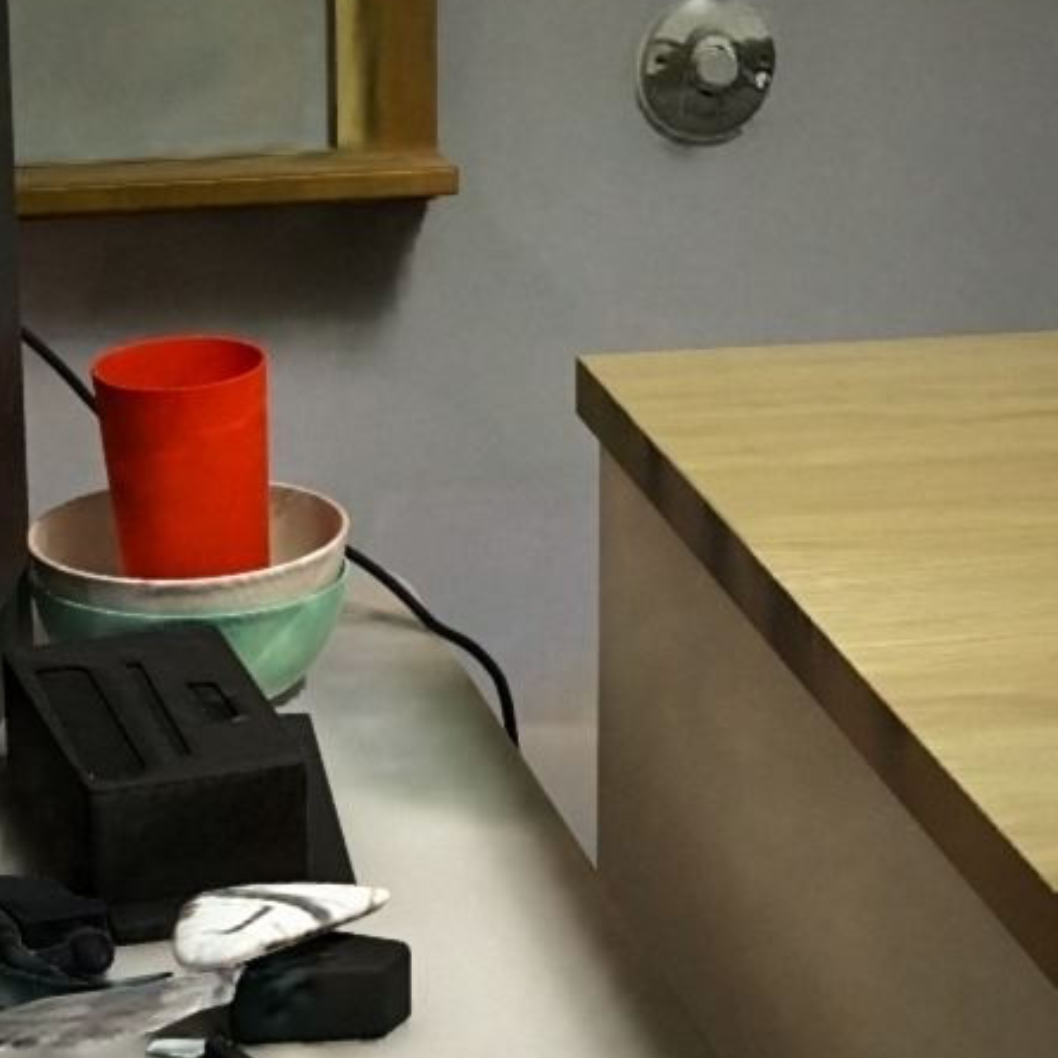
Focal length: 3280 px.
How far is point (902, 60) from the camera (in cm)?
176.9
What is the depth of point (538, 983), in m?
1.24
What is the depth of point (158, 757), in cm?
130.3
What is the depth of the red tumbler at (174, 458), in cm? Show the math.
True size: about 7.5 cm
Opposite edges: (105, 462), (268, 454)
Apparent size = sqrt((268 - 105)^2 + (462 - 454)^2) = 163 px
Depth = focal length * true size / apparent size = 3280 * 7.5 / 163 = 150.9 cm
